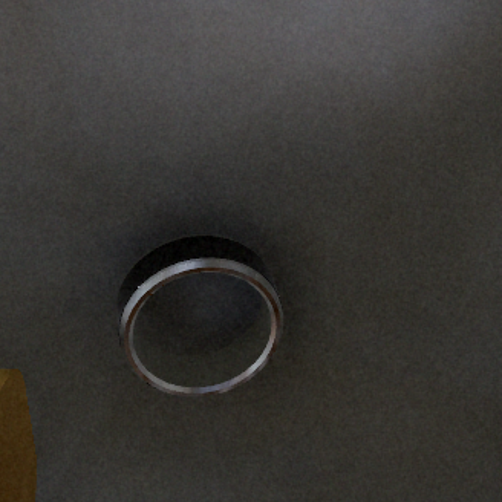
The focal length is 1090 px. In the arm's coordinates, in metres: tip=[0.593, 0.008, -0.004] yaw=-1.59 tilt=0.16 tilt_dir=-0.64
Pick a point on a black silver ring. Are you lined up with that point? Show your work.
Black silver ring: at (169, 374)
Going straight down, the gripper lands at: (241, 163)
Offset right in the picture ≈ -0.010 m
Offset up in the picture ≈ -0.027 m
Picture right, in the arm's axes = (cos(yaw), sin(yaw)) = (cos(-1.59), sin(-1.59)) = (-0.019, -1.000)
Picture up, in the arm's axes = (-sin(yaw), cos(yaw)) = (1.000, -0.019)
Move = offset right · picture right + offset up · picture up = -0.010 · (-0.019, -1.000) + (-0.027) · (1.000, -0.019) = (-0.027, 0.011) m
New position = tip + move = (0.593, 0.008) + (-0.027, 0.011) = (0.566, 0.019) m
Distance to move = √((-0.027)² + 0.011²) = 0.029 m
Lined up (within 0.02 m)? 0.029 ≥ 0.02, so no
